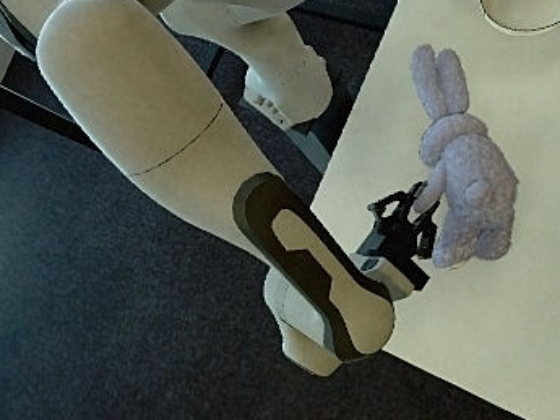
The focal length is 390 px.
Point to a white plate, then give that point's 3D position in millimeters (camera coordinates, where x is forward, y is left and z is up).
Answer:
(516, 5), at (764, -463, 392)

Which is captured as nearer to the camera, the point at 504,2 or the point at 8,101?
the point at 504,2

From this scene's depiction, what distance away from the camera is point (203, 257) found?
6.053 ft

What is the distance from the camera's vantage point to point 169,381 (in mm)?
1762

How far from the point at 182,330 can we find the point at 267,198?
163.3 cm

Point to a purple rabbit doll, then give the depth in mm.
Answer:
(468, 218), 575 mm

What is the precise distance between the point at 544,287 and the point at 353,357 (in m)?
0.485

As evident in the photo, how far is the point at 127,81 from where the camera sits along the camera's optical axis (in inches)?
11.58

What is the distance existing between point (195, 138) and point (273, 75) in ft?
1.631

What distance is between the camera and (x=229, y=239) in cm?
35.7

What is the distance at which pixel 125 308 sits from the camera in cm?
194.8

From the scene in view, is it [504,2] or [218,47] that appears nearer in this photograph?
[504,2]

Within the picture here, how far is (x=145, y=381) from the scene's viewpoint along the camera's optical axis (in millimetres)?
1811

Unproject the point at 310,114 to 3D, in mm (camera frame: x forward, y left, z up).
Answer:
(906, -74, 209)

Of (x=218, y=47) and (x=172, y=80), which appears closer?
(x=172, y=80)

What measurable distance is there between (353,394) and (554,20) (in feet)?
4.324

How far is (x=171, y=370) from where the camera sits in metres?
1.773

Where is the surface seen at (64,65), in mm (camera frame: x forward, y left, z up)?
(289, 144, 94)

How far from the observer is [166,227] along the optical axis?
1964mm
